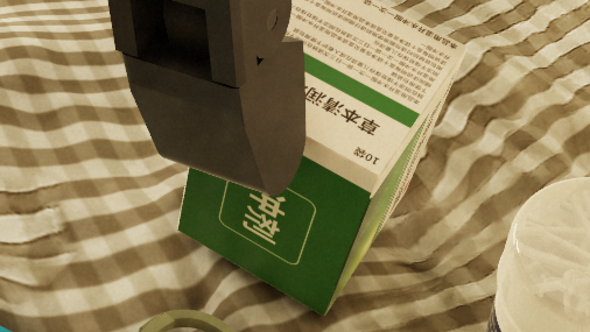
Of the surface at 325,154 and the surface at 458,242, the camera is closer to the surface at 325,154.
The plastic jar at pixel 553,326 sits 36.9 cm from the camera.
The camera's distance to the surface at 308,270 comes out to 43.5 cm.
